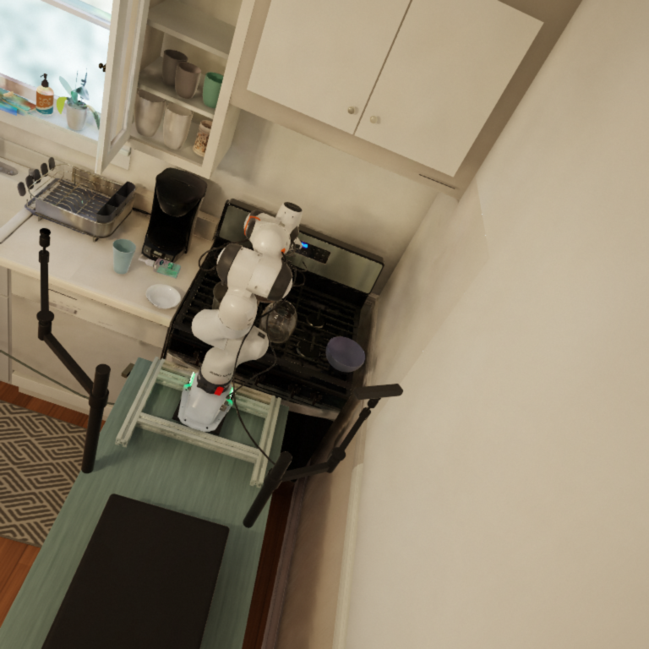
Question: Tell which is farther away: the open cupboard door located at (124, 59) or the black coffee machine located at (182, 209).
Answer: The black coffee machine is deeper.

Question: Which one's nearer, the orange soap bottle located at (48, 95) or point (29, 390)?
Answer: The orange soap bottle located at (48, 95) is closest.

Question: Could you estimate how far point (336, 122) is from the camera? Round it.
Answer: Looks like 194 cm.

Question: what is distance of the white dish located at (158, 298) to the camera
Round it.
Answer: 226 cm from the camera.

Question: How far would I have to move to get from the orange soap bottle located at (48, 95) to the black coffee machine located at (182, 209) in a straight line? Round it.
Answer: That's roughly 76 cm.

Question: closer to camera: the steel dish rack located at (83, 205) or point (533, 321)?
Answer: The closer one is point (533, 321).

